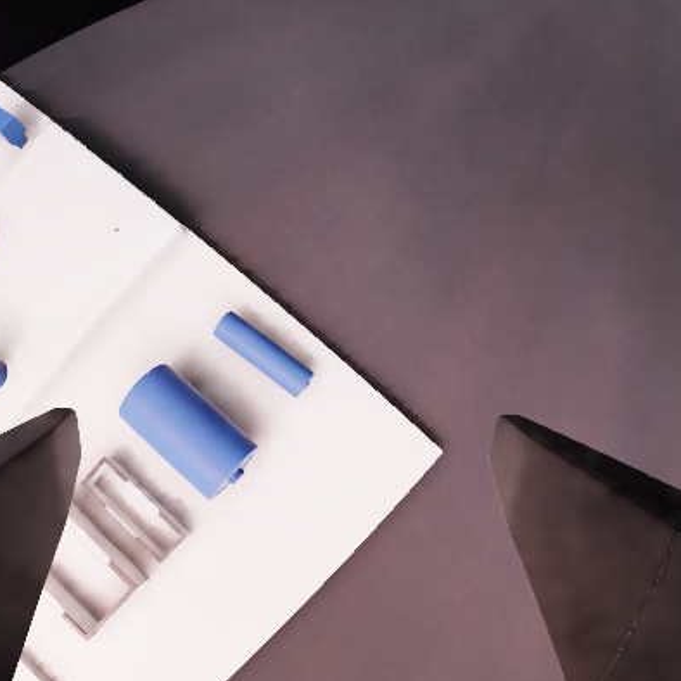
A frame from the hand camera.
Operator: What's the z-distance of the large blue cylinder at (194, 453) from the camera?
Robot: Approx. 24.9 cm
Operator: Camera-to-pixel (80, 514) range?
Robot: Approx. 27.0 cm
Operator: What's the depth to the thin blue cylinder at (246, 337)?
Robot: Approx. 27.7 cm
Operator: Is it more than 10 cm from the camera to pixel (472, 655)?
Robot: Yes
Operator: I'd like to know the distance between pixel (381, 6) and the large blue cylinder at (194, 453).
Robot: Approx. 28.5 cm
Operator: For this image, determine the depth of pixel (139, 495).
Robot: Approx. 27.6 cm
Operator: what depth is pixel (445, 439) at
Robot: Approx. 29.2 cm
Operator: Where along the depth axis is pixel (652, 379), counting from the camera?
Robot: Approx. 30.2 cm
